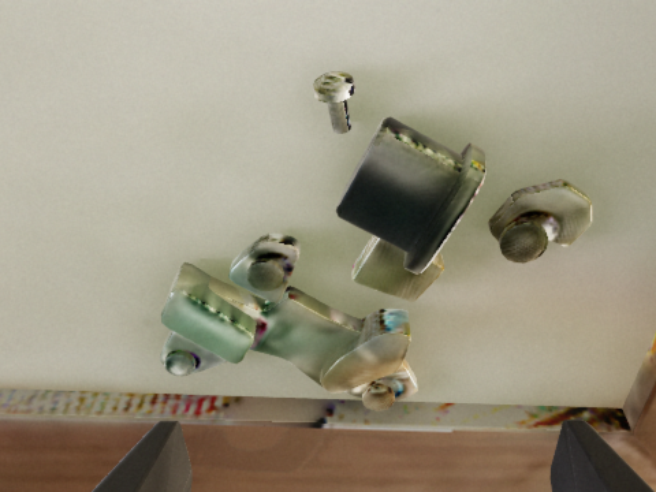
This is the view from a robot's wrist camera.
### Under 100 millimeters from the camera, the surface at 604,481? Answer yes or no.
Yes.

### Estimate how far from the lens the surface at 97,446 is.
136 millimeters.

### What is the Euclidean distance between the small grey fitting at 533,217 and the surface at 97,446?
99 millimeters.

### I'd like the distance from the camera to the small grey screw at 330,86.
92 millimeters.

### Would the small grey fitting at 533,217 be more than 50 millimeters from the camera in this shot? Answer yes or no.
Yes.

### Estimate depth: the surface at 233,353.
117 millimeters.

### How far is the surface at 384,358 from me, looking through this camera?
118 millimeters.

### Estimate the real-world distance between the surface at 328,320 and the small grey screw at 330,86.
45 millimeters.

